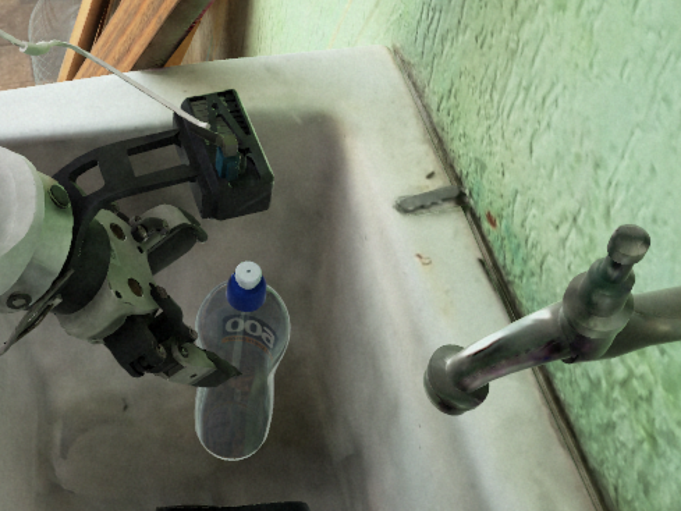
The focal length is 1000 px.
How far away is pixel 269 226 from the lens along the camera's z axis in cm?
69.9

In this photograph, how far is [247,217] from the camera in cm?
68.4

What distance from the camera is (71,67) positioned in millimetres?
1176

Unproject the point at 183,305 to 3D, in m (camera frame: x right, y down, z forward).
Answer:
(-0.117, 0.037, 0.742)

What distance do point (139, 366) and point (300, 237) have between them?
201 millimetres

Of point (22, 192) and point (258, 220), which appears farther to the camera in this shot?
point (258, 220)

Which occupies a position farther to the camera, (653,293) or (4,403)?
(4,403)

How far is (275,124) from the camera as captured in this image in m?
0.621

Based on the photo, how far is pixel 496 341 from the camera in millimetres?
321

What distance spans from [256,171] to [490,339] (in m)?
0.216

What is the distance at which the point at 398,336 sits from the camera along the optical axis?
579 millimetres

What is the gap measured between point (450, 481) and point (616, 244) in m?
0.282

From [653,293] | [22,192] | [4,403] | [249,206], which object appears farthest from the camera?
[4,403]

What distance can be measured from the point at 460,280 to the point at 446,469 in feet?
0.330

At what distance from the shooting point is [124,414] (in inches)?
30.86

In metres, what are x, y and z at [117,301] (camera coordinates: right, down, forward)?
(-0.117, 0.024, 0.519)

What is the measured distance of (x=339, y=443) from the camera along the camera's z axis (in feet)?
2.410
